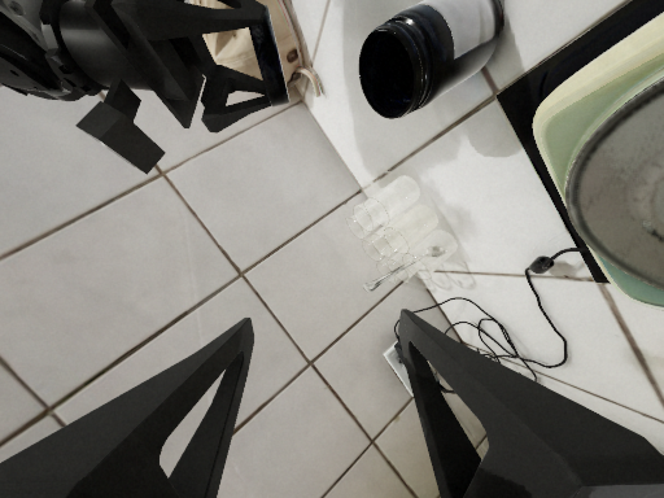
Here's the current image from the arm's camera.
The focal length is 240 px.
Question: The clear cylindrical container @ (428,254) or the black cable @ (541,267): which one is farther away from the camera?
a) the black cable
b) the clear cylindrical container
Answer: b

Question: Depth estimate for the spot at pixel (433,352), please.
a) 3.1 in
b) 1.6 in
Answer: a

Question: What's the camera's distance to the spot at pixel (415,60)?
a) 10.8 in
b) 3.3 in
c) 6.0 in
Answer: c

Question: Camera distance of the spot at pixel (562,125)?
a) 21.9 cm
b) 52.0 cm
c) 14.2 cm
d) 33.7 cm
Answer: c

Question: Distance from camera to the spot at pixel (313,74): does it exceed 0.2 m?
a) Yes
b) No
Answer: a

